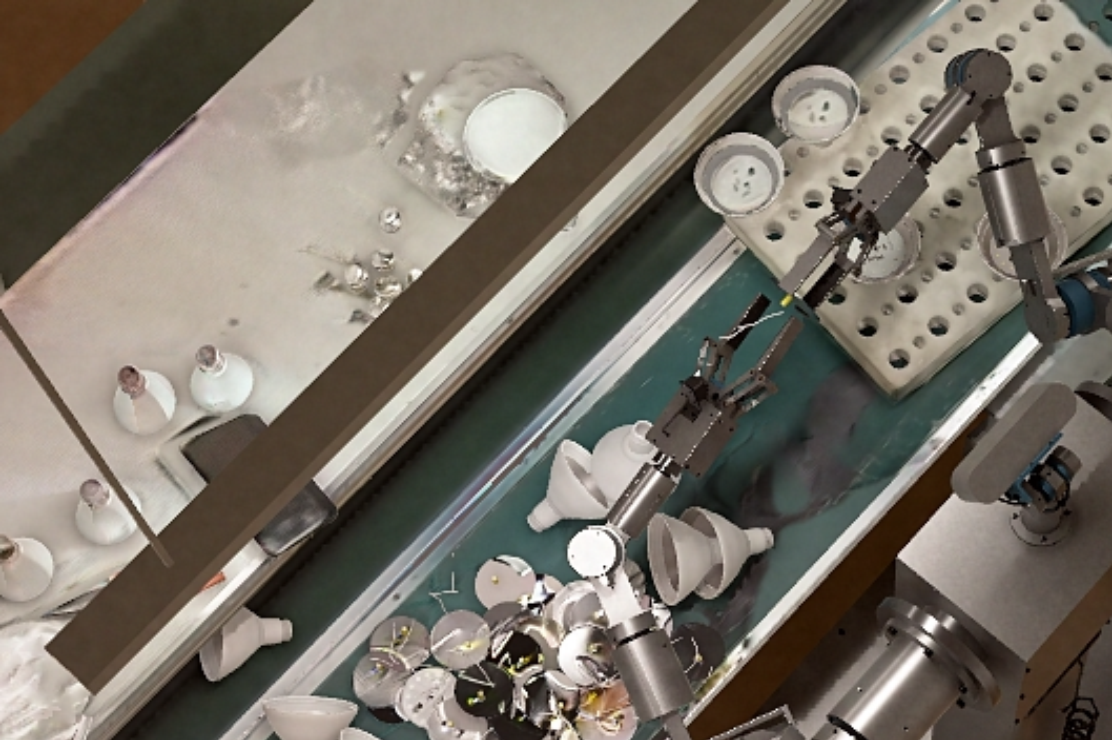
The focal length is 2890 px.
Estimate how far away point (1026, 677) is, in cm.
312.5
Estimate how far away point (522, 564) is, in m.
3.751
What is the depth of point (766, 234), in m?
3.900
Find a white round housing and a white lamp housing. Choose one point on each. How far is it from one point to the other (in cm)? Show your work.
White round housing: pixel (833, 108), depth: about 386.3 cm
White lamp housing: pixel (312, 726), depth: about 358.8 cm
Difference across the image: about 103.3 cm
Depth difference = 386.3 - 358.8 = 27.5 cm
Straight-line distance = sqrt(difference across the image^2 + depth difference^2) = sqrt(103.3^2 + 27.5^2) = 106.9 cm
